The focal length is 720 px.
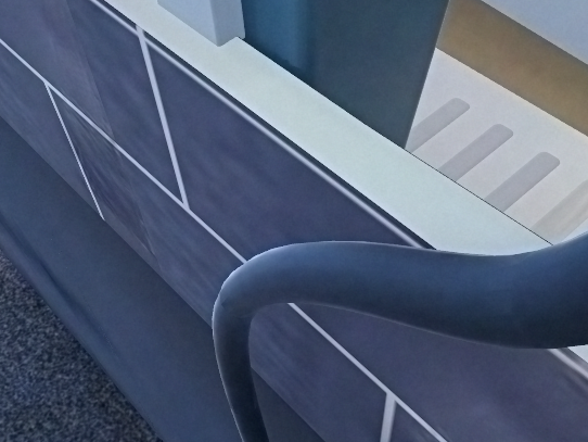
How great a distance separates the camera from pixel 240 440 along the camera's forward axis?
0.371 m

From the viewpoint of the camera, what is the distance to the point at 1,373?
793 millimetres

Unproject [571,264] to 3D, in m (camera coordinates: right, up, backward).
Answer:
(0.017, -0.003, -0.046)

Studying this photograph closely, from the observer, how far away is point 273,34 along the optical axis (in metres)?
0.122

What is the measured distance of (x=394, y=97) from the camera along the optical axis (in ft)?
0.489

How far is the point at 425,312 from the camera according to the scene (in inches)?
2.39

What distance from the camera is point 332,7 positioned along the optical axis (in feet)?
0.380

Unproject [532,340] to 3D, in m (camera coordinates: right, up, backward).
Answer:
(0.017, -0.009, -0.051)

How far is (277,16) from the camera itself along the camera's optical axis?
118 mm

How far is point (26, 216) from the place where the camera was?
50.6 cm

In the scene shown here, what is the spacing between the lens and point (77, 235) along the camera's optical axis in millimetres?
386
